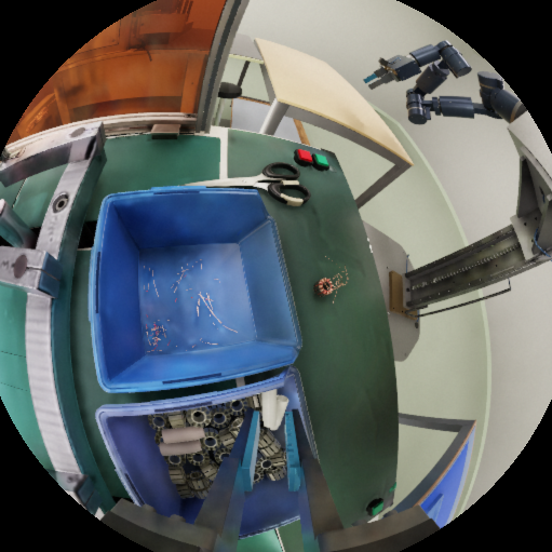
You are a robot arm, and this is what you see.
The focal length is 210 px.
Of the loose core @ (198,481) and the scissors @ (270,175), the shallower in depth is the loose core.
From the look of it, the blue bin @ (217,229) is 16.4 centimetres from the camera.
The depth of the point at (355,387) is 19.1 centimetres.
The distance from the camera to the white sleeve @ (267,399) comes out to 13.0 centimetres.
